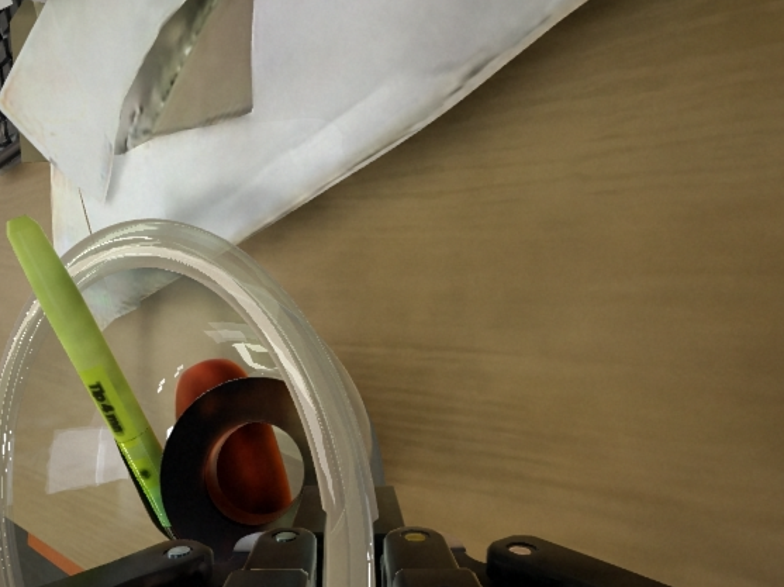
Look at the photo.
Prompt: Distance from the jaw tips to the yellow-green pen at [48, 273] along the approach axis?
Response: 2.3 centimeters.

Prompt: What two moves in the plane perpendicular to the gripper's axis would put the TCP in line with the yellow-green pen at [48, 273]?
Response: Left by 9.7 centimeters and up by 7.2 centimeters.

